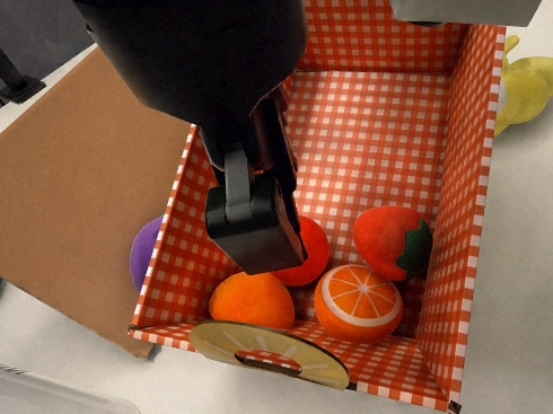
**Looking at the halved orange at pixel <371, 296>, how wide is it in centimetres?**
5.5 centimetres

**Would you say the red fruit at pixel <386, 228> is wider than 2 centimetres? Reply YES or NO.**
YES

